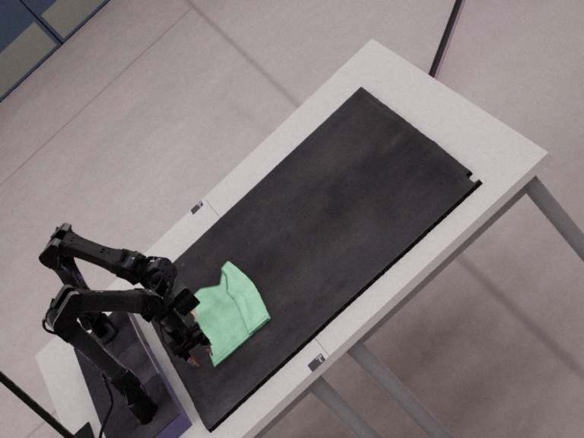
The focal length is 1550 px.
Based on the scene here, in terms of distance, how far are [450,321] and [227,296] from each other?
90.4 cm

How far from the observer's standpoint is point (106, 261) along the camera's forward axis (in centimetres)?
447.2

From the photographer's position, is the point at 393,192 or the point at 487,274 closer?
the point at 393,192

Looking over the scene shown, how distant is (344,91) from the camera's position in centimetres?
506.8

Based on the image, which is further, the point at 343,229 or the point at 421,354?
the point at 421,354

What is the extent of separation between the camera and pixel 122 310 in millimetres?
4168

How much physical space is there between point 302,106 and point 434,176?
41.01 inches

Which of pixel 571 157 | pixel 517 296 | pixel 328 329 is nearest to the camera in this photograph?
pixel 328 329

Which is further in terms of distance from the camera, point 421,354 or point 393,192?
point 421,354

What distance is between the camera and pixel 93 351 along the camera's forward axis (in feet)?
13.668

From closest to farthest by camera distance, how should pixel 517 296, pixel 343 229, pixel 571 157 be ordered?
pixel 343 229, pixel 517 296, pixel 571 157

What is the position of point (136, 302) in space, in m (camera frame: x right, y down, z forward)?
(-0.419, 0.225, 4.170)

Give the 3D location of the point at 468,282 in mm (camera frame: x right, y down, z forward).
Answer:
(594, 213, 5192)

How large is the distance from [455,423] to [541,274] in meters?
0.593

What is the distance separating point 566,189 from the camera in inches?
204.45

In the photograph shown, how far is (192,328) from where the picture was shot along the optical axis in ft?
14.115

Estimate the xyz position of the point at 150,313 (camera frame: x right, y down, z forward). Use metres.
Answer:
(-0.385, 0.257, 4.193)

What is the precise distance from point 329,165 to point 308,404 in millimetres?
994

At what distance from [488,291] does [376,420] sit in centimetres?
56.1

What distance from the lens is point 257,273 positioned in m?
4.551

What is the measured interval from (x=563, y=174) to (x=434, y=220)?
4.280 ft

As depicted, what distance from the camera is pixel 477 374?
15.771 ft

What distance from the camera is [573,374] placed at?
450.2cm
